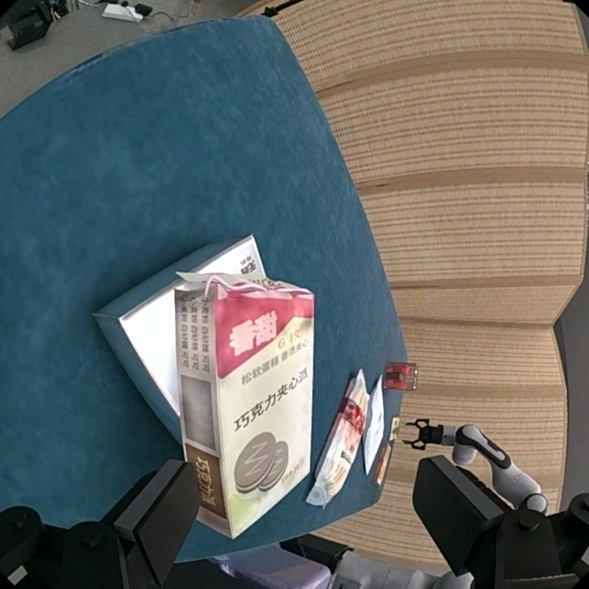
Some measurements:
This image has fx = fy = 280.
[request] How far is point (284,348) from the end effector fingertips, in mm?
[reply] Distance from the claw tips to point (284,348) is estimated at 112 millimetres.
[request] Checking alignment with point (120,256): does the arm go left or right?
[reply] To bring the tool in line with point (120,256), nudge it left.
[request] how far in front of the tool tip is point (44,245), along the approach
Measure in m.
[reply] Counting only the direction the gripper points, point (44,245) is ahead of the jaw tips by 0.036 metres.
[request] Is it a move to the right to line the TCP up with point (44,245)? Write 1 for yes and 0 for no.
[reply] 0
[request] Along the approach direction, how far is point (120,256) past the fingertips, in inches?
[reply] Point (120,256) lies ahead of the gripper tips, along the gripper axis, by 3.3 inches.
